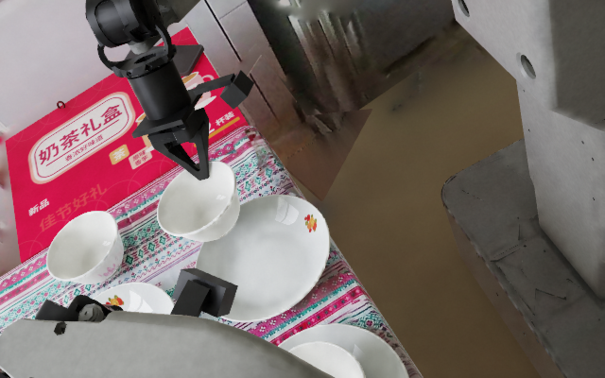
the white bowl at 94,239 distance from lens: 90.8 cm.
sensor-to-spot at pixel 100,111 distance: 113.6 cm.
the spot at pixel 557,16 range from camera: 50.7 cm.
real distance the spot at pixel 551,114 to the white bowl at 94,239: 63.3 cm.
